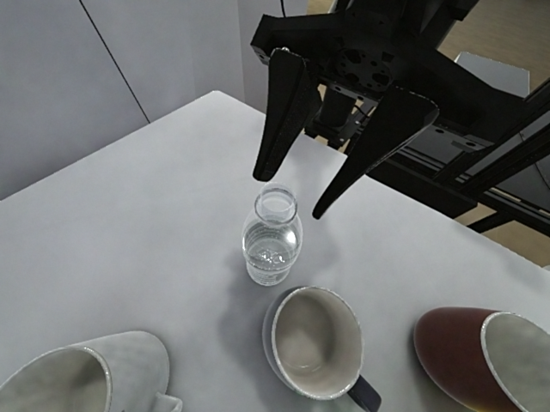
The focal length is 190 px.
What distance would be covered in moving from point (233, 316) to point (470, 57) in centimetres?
117.1

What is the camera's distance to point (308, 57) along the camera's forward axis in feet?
0.383

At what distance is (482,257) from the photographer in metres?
0.299

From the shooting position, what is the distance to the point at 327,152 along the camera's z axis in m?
0.405

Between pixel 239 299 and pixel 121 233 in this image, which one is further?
pixel 121 233

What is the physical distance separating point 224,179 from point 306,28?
276mm

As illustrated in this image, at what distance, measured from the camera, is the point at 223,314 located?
237 millimetres

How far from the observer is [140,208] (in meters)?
0.307

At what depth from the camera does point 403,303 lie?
0.257 meters

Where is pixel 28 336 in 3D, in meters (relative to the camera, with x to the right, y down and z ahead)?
(-0.280, 0.149, 0.214)

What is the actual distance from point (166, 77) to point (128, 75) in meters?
0.086

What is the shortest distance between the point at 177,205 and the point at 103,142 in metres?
0.237

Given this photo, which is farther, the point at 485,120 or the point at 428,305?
the point at 428,305

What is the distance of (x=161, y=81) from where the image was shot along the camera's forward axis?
42.1 cm

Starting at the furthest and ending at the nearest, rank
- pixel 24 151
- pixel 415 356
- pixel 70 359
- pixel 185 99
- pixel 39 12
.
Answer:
pixel 185 99
pixel 24 151
pixel 39 12
pixel 415 356
pixel 70 359

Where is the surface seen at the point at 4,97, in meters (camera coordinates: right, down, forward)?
(-0.376, -0.151, 0.261)

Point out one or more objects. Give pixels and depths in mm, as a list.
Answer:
- clear water bottle (272, 215): 119 mm
- dark grey mug (305, 340): 224 mm

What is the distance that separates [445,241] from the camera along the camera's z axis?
0.310 meters
